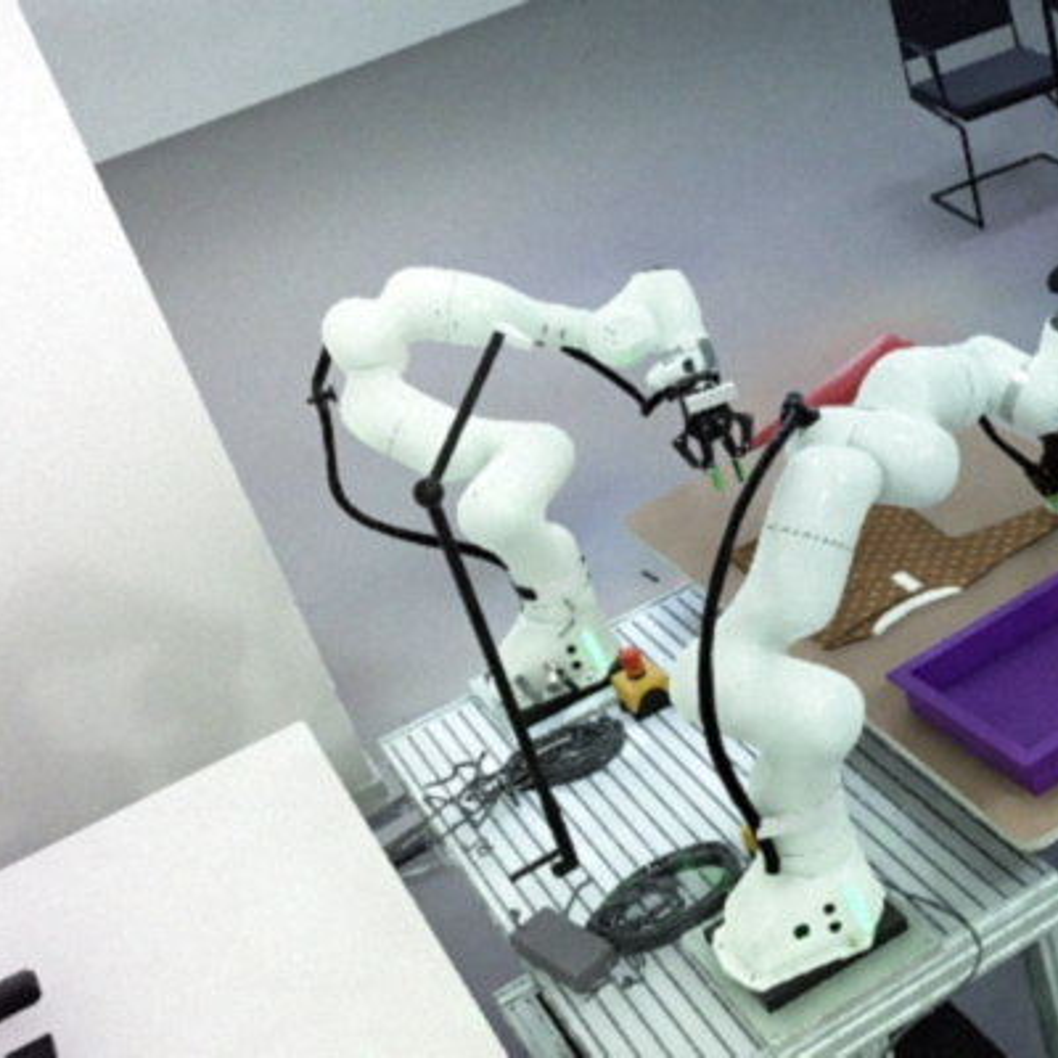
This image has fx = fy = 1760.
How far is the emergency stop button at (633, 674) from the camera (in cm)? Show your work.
Real span ≈ 11.1 cm
Endpoints: (622, 650), (653, 713)
Span in pixels = √((653 - 622)² + (713 - 650)²) = 70 px
Distance from the camera = focal length · real span / span in pixels = 1760 · 11.1 / 70 = 279.1 cm
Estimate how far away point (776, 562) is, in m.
2.015
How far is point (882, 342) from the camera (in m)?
3.706
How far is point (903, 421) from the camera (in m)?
2.087
